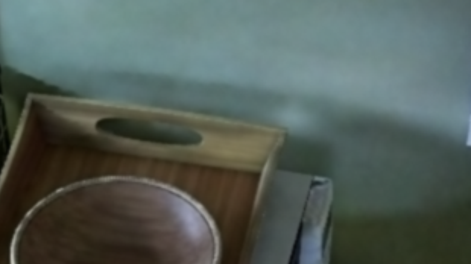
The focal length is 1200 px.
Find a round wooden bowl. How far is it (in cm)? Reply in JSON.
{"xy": [117, 263], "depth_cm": 147.6}
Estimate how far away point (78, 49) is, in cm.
170.0
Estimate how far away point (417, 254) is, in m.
1.840
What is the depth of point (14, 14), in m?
1.681
